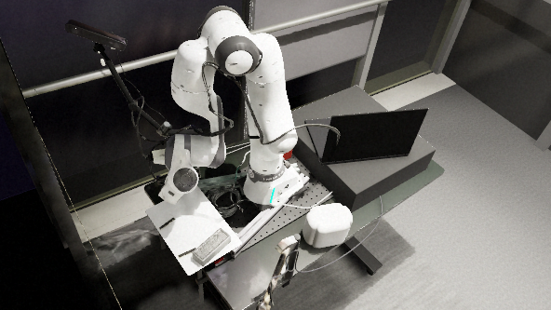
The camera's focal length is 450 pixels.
The laptop @ (360, 138) and the spot at pixel (450, 194) sit about 1.46 meters from each other.
The white case @ (318, 224) is at a depth of 1.47 meters.
Between the laptop @ (360, 138) and the spot at pixel (359, 296), the more distant from the lens is the spot at pixel (359, 296).
The spot at pixel (152, 227) lies at roughly 2.44 meters from the camera.
